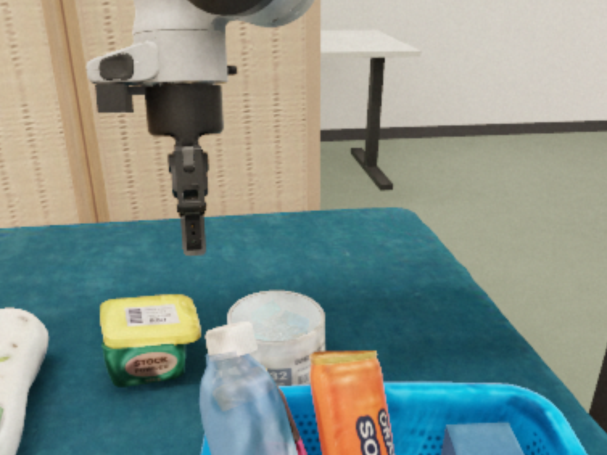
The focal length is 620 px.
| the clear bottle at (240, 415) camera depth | 15.4 inches |
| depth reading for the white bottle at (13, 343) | 23.0 inches |
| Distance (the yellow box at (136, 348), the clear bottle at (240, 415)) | 9.4 inches |
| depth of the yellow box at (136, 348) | 23.6 inches |
